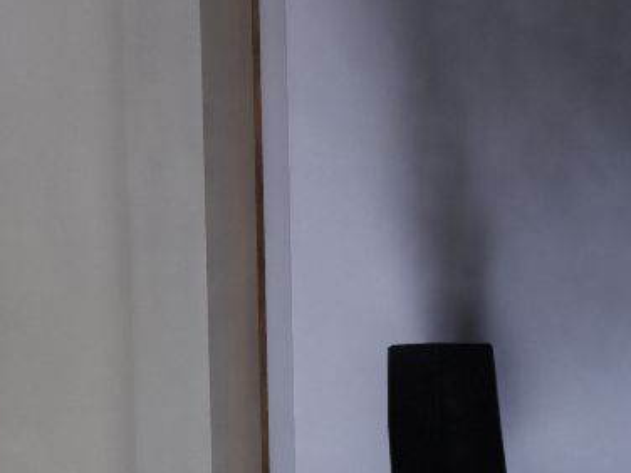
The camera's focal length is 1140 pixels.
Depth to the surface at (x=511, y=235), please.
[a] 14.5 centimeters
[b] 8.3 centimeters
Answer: a
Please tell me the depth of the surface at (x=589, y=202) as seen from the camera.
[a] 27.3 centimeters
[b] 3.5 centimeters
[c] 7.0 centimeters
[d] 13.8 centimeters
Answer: d
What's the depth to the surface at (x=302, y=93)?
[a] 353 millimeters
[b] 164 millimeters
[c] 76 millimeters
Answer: b
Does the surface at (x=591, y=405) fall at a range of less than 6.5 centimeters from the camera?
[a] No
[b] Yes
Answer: a
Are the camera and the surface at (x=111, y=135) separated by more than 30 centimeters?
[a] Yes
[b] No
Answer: b
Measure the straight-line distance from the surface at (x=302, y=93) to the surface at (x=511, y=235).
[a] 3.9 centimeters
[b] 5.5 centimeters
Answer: a
